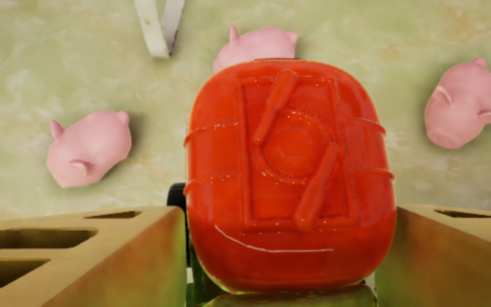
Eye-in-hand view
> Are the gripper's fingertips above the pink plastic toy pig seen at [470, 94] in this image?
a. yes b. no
b.
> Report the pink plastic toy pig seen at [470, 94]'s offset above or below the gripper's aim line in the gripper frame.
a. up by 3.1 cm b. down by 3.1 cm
b.
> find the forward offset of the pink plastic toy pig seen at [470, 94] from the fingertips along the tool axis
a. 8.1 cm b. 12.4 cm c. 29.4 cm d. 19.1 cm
d.
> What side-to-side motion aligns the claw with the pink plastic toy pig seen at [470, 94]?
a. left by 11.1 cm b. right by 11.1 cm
b.
